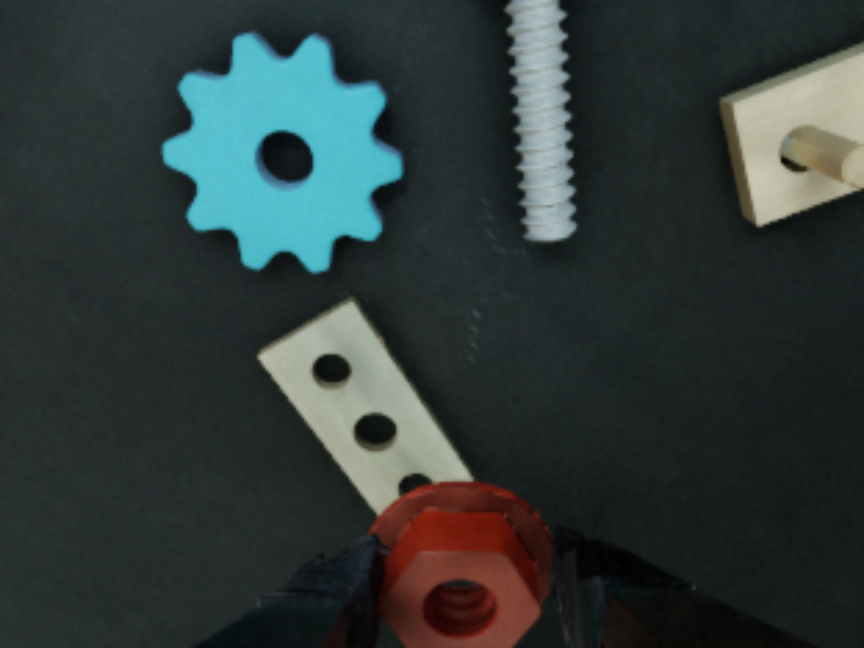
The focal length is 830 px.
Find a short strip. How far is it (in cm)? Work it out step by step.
Pixel: (397, 458)
Opposite edges: (304, 324), (406, 476)
Size in pixels = √((406 - 304)² + (476 - 324)²) = 183 px
Real size ≈ 5.2 cm
Distance from the camera = focal length · real size / size in pixels = 830 · 5.2 / 183 = 23.6 cm
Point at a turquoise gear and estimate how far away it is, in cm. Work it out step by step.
Pixel: (236, 206)
Opposite edges: (163, 152), (398, 152)
Size in pixels = 398 - 163 = 235 px
Real size ≈ 5.3 cm
Distance from the camera = focal length · real size / size in pixels = 830 · 5.3 / 235 = 18.7 cm
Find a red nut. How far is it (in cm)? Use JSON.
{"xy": [474, 530], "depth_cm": 13.7}
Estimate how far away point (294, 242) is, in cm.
19.9
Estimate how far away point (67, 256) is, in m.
0.209
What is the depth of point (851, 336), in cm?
22.6
